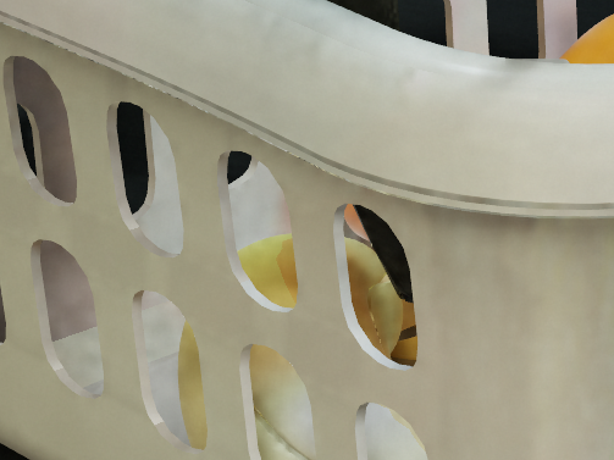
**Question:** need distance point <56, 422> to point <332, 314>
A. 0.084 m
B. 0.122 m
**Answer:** A

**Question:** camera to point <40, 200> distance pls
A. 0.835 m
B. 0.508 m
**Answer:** B

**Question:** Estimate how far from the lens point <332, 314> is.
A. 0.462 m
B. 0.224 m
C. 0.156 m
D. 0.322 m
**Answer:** A

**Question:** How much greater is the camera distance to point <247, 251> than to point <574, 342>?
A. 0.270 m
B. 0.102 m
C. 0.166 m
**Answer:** B

